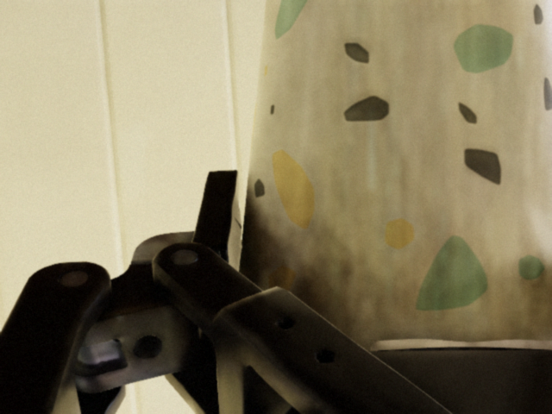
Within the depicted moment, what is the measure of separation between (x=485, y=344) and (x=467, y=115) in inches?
1.71

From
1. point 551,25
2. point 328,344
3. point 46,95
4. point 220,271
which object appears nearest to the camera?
point 328,344

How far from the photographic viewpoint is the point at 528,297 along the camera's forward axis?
122 mm

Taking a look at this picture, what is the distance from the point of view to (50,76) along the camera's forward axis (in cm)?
42.5

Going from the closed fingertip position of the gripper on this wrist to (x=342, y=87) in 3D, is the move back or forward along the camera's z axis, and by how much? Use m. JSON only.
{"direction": "back", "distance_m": 0.047}

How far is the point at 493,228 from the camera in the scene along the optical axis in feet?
0.393

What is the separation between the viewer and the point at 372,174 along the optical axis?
12.1cm

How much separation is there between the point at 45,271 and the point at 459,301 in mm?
74

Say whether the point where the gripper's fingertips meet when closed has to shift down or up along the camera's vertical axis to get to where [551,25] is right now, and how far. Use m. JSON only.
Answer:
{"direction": "up", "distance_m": 0.033}

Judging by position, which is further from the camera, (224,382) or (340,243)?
(340,243)

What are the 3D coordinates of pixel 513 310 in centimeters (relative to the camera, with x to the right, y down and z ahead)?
(4.4, 1.9, 12.0)

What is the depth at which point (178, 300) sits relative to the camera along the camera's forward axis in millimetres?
107

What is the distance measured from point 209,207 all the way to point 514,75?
67 mm

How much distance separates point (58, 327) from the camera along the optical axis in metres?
0.098

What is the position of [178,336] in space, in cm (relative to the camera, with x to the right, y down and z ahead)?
(-1.8, 2.3, 11.6)

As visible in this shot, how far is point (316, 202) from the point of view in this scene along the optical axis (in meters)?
0.125

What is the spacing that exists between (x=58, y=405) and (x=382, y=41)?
8.3 centimetres

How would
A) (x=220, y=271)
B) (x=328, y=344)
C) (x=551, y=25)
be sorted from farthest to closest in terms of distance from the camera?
1. (x=551, y=25)
2. (x=220, y=271)
3. (x=328, y=344)

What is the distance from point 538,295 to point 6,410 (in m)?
0.094

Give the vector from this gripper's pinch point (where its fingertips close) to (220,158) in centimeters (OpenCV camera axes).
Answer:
(-6.9, -2.9, 27.9)

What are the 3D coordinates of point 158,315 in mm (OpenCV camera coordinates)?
(-20, 19, 113)

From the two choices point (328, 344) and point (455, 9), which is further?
point (455, 9)

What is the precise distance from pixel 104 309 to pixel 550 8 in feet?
0.350

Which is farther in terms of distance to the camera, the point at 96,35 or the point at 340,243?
the point at 96,35

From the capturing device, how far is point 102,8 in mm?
426

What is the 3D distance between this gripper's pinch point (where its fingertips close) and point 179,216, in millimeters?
295

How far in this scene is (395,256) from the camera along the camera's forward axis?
0.119 m
